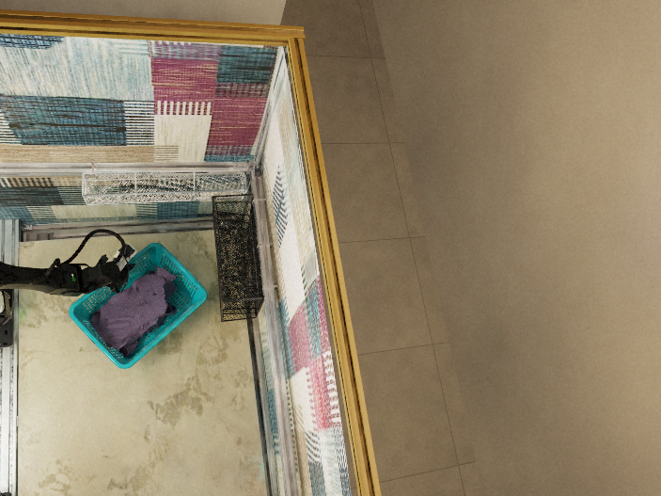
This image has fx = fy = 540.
[request] Along the viewing direction, how far away is the crumpled purple cloth seen at column 116, row 329, in cm? Return JSON.
[reply] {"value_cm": 172}
[request] Along the viewing direction, how far away is the black wire mesh rack seen at column 259, row 302, in cm? Return JSON.
[reply] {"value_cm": 170}
[request] Along the viewing direction, how far away is the teal plastic basket seen at column 200, row 294, in cm? Return JSON.
[reply] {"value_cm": 178}
[request] Along the viewing direction, how far away is the spot at column 269, row 475, in cm? Return JSON.
[reply] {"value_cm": 177}
[request] Along the viewing direction, how far away is the white wire mesh basket seen at column 86, row 194, in cm? Return JSON.
[reply] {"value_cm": 152}
